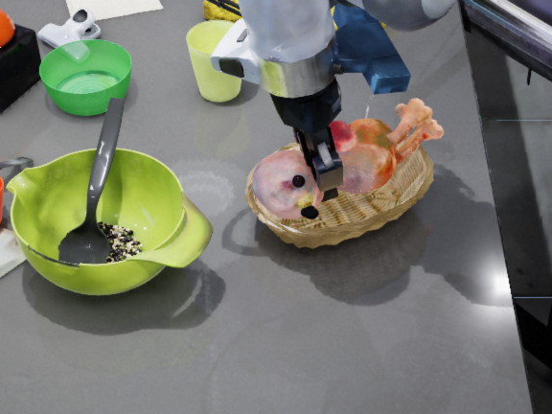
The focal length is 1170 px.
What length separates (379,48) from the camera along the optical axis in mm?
1196

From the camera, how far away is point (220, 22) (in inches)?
60.23

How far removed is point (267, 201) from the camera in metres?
1.290

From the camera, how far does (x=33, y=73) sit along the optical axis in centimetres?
156.1

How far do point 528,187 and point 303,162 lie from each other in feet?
5.177

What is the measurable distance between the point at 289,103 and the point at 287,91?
2.9 centimetres

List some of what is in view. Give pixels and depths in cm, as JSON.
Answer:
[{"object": "dark utensil", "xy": [81, 241], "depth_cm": 132.1}, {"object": "green bowl", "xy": [73, 76], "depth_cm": 157.8}]

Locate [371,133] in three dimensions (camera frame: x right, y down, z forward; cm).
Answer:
(10.6, -8.2, 130.5)

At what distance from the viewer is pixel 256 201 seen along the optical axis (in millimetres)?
1322

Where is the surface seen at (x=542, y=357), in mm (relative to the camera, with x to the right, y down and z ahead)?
(519, 293, 2270)

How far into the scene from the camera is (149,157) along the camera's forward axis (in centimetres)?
132.3

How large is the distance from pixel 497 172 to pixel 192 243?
1.699 m

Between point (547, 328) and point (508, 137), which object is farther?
point (508, 137)

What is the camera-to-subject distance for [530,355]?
2.393 m

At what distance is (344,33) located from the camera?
1210 millimetres

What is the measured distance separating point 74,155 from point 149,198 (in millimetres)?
99

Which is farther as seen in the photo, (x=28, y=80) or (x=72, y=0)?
(x=72, y=0)

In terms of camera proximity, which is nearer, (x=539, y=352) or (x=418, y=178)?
(x=418, y=178)
